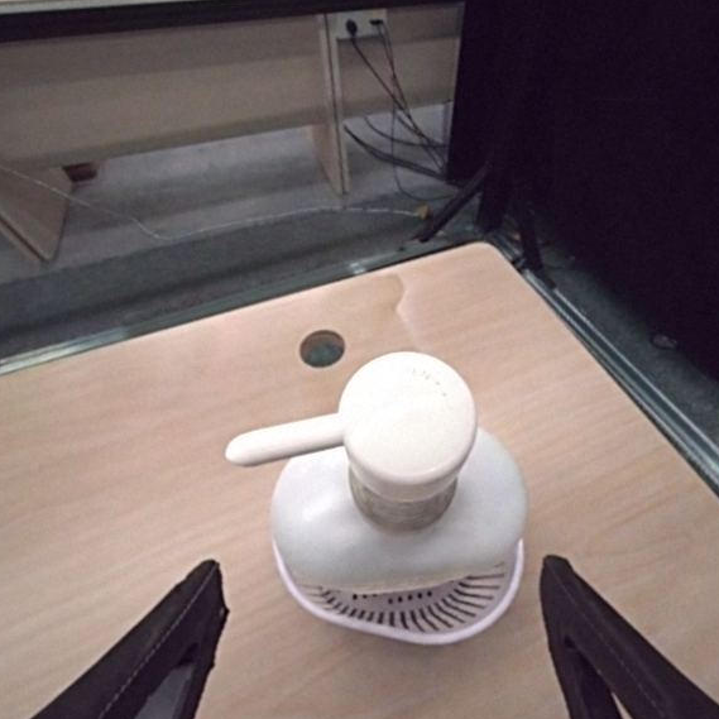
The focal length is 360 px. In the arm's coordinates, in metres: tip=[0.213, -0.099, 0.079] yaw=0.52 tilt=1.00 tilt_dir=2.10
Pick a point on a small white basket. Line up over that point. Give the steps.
Small white basket: at (482, 618)
Going straight down, the gripper lands at: (385, 585)
Error right in the picture ≈ 0.048 m
Error up in the picture ≈ -0.011 m
Picture right, in the arm's axes = (cos(yaw), sin(yaw)) = (cos(0.52), sin(0.52)) = (0.868, 0.497)
Picture up, in the arm's axes = (-sin(yaw), cos(yaw)) = (-0.497, 0.868)
Move = error right × picture right + error up × picture up = 0.048 × (0.868, 0.497) + (-0.011) × (-0.497, 0.868) = (0.047, 0.014) m
Target = tip + move = (0.213, -0.099) + (0.047, 0.014) = (0.260, -0.085) m
Length of the move = √(0.047² + 0.014²) = 0.049 m
Lined up before moving (within 0.02 m)? 0.049 ≥ 0.02, so no
